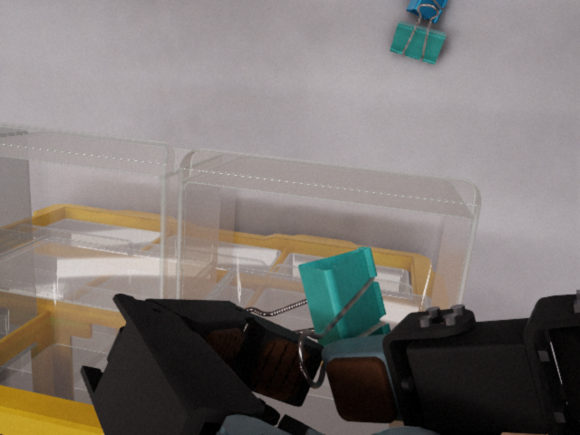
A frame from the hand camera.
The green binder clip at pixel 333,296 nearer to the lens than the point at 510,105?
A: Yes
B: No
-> A
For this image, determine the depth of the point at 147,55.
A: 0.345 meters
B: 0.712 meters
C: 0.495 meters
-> C
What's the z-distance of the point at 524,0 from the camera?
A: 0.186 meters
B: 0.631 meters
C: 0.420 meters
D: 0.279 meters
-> C
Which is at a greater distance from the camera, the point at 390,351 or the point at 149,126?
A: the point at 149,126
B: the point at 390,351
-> A
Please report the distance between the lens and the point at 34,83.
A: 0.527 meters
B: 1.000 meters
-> A
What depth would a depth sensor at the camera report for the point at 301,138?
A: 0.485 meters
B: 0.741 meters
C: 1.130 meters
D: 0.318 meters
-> A
